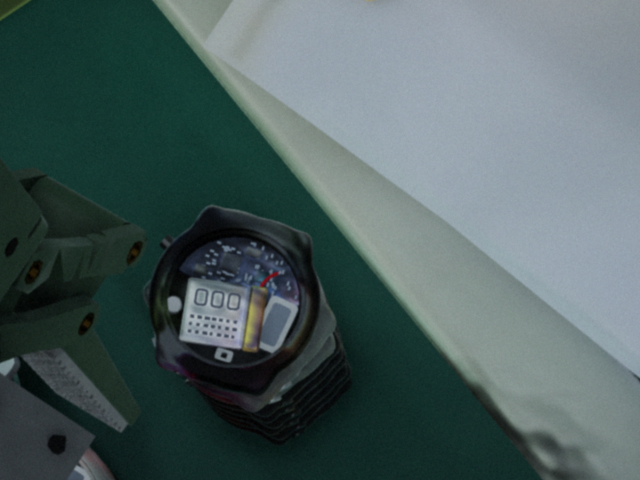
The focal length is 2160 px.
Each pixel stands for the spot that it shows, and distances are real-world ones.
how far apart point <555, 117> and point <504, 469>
~10.9 centimeters

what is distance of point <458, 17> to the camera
~61.8 centimeters

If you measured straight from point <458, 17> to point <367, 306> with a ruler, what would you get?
~9.6 centimeters

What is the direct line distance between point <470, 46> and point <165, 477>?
~15.6 centimeters

